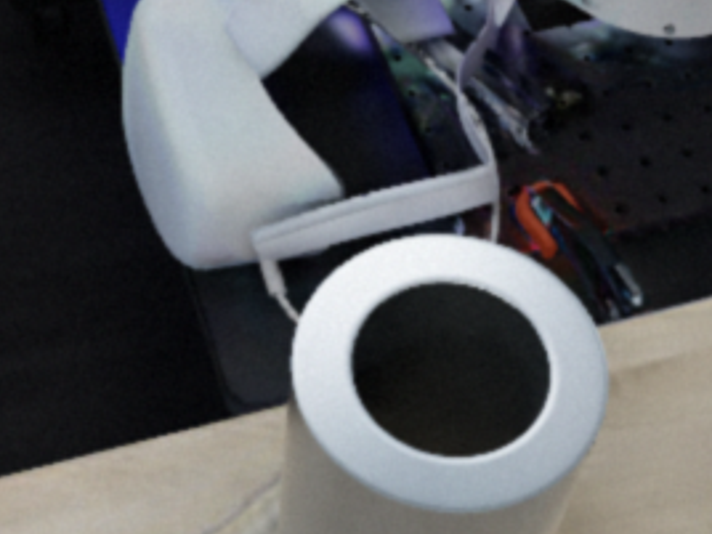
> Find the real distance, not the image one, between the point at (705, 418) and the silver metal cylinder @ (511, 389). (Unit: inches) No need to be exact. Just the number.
6
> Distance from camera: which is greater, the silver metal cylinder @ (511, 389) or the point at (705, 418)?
point at (705, 418)
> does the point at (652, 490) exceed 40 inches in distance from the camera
Nope.
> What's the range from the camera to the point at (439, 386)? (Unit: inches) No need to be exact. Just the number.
23
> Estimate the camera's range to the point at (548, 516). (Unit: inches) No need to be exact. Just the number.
21
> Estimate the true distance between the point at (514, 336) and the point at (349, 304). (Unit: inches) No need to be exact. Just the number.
2
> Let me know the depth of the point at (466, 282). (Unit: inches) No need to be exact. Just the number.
21
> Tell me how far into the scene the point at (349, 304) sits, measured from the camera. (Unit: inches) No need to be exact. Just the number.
21
